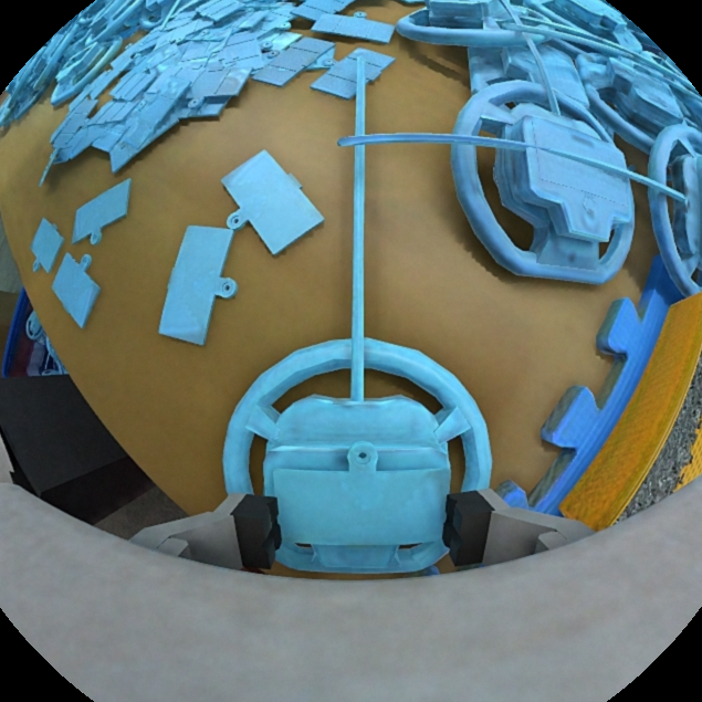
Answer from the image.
Checking: how far is the light blue steering wheel located at 558,198 from my camera right now?
[A] 18.2cm
[B] 8.3cm
[C] 1.7cm
[D] 3.8cm
B
Camera-to-blue foam mat located at 579,438 range?
[A] 2.9cm
[B] 5.5cm
[C] 10.3cm
C
From where the camera stands, is the light blue rectangular plate located at 339,83 or the light blue cover plate located at 369,493 closer?
[A] the light blue rectangular plate
[B] the light blue cover plate
B
